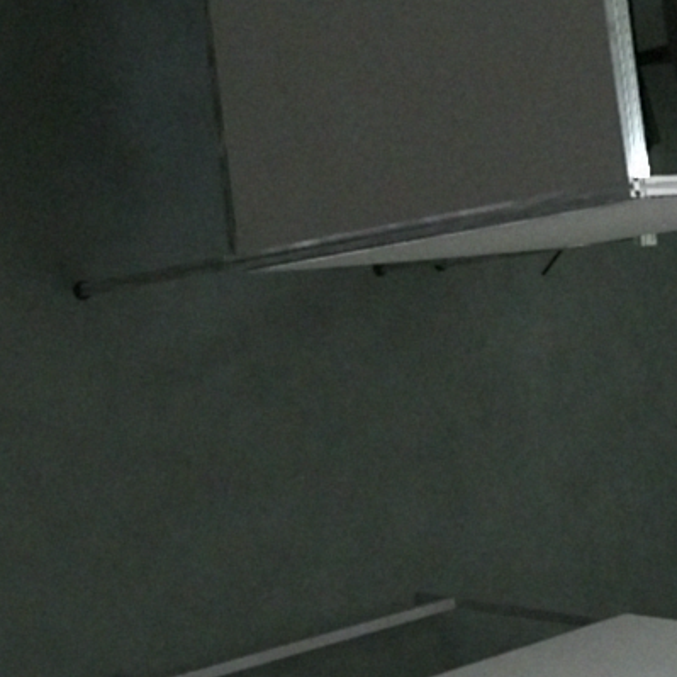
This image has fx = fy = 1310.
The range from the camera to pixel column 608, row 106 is 6.6 feet.
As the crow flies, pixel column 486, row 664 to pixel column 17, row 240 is 5.0 feet.
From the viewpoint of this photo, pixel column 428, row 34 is 7.4 feet away.
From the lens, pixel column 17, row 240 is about 10.6 feet away.
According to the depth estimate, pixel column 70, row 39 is 11.0 feet from the camera.
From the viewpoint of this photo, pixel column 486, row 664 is 10.1 feet away.
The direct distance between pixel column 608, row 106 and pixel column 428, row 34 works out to 1.3 feet.
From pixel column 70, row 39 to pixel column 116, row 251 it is 1.9 feet.
